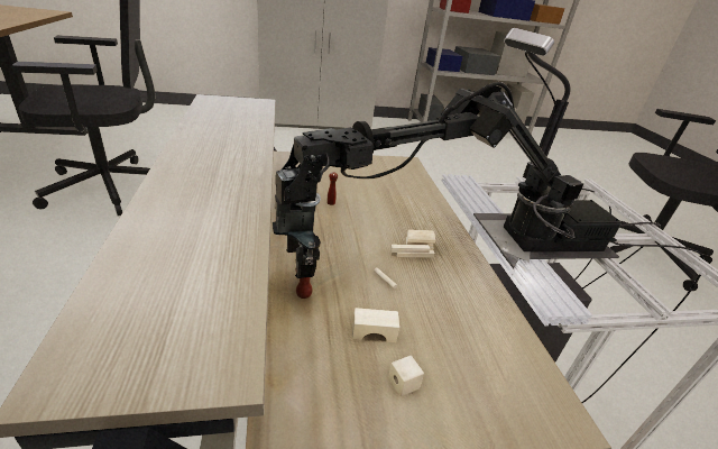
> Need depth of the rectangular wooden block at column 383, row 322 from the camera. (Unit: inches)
20.8
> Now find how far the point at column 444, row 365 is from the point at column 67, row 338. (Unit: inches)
16.2
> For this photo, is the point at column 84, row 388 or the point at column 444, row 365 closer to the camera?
point at column 84, row 388
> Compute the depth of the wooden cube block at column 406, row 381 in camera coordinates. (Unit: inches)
18.1
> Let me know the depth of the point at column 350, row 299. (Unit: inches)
23.7
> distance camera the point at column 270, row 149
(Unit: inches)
27.8
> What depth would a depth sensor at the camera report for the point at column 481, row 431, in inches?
17.6
